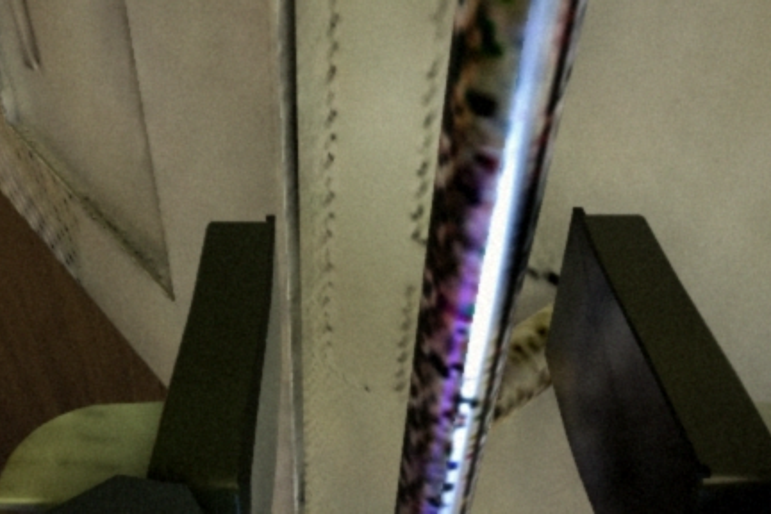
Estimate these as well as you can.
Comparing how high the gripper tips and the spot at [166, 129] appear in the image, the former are lower.
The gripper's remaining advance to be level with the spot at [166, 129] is 13 centimeters.
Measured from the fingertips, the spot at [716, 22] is 4 centimeters away.
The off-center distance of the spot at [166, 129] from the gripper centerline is 6 centimeters left.
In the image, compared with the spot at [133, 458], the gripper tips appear higher.
